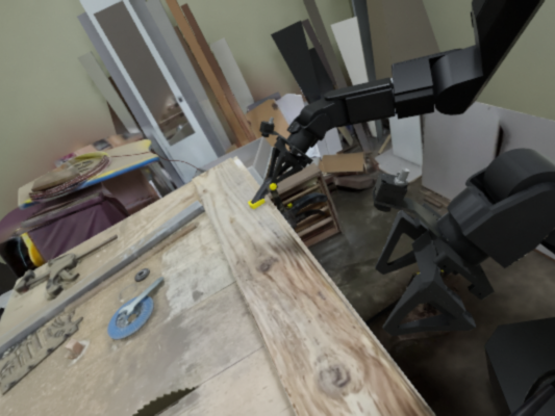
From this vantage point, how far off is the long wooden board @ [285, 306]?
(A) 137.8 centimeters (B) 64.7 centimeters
(B)
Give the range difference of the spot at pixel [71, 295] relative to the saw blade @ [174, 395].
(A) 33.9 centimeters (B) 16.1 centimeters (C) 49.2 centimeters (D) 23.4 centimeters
(A)
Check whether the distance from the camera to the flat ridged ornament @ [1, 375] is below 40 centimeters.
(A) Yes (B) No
(B)
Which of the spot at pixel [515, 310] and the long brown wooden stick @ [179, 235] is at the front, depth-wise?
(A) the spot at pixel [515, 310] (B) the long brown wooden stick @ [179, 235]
(B)
